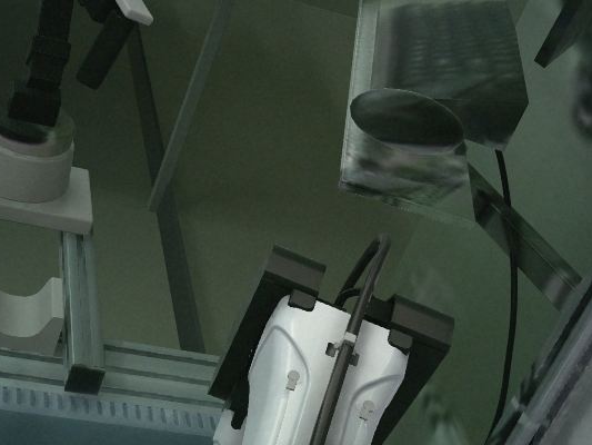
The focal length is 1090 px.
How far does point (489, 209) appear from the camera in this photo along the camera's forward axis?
2.772 ft

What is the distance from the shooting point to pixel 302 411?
0.446 m

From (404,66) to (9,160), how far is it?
1.437ft

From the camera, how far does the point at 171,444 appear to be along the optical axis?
0.959 metres

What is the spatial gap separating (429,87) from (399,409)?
1.112ft

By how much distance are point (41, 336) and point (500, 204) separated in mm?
430

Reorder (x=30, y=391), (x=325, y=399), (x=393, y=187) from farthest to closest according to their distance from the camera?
(x=30, y=391), (x=393, y=187), (x=325, y=399)

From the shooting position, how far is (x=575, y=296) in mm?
757

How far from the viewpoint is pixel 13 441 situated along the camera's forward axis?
35.28 inches

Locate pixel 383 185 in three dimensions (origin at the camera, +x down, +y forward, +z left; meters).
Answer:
(-0.025, 0.721, -0.058)

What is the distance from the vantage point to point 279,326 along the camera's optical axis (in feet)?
1.562

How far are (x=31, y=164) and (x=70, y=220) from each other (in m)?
0.071

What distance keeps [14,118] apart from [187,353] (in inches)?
11.39

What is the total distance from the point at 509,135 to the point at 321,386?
1.287 ft

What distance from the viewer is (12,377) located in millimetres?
970

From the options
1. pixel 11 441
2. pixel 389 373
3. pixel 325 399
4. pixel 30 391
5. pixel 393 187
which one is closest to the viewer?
pixel 325 399

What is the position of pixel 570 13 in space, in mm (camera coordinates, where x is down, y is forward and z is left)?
(-112, 588, -148)

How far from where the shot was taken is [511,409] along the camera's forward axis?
80.4cm

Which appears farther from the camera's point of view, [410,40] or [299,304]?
[410,40]

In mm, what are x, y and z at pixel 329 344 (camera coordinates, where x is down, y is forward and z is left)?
(53, 473, -14)

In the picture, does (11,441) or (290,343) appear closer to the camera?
(290,343)

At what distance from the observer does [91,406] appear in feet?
3.169

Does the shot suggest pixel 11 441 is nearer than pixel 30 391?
Yes
